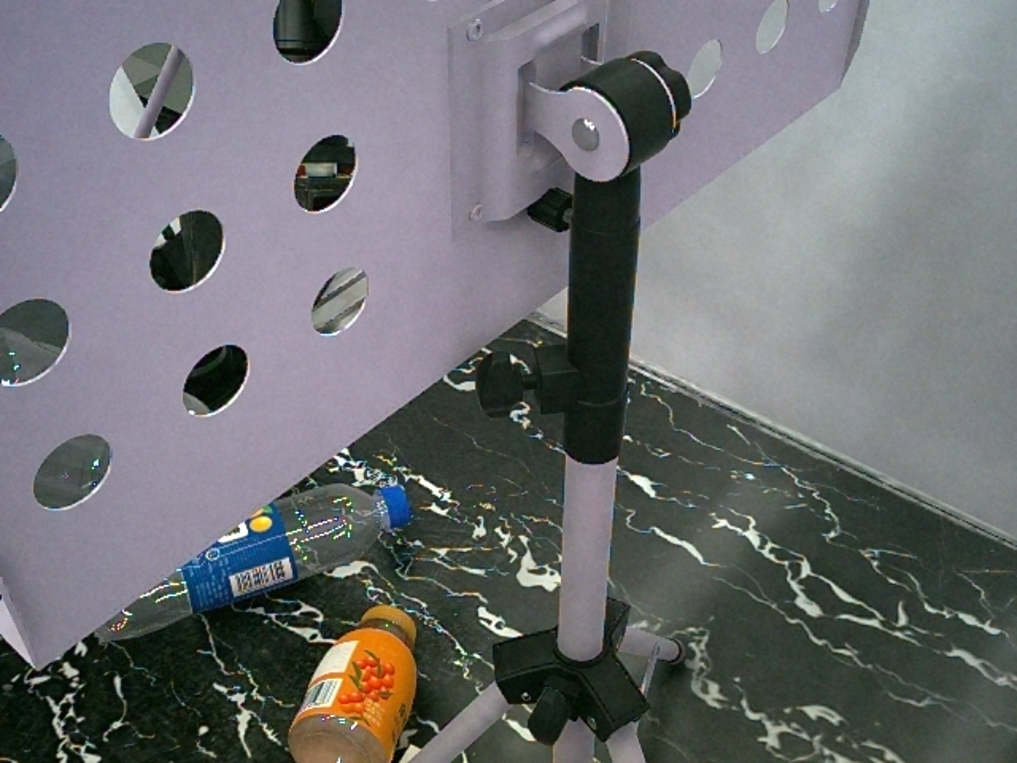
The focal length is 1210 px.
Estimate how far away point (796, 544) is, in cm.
91.1
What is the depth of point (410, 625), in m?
0.82
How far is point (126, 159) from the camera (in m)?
0.26
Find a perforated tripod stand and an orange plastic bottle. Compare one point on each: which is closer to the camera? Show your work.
Perforated tripod stand: at (596, 110), depth ~ 33.6 cm
Orange plastic bottle: at (377, 711), depth ~ 73.1 cm
Comparison: 33.6 < 73.1
Answer: perforated tripod stand
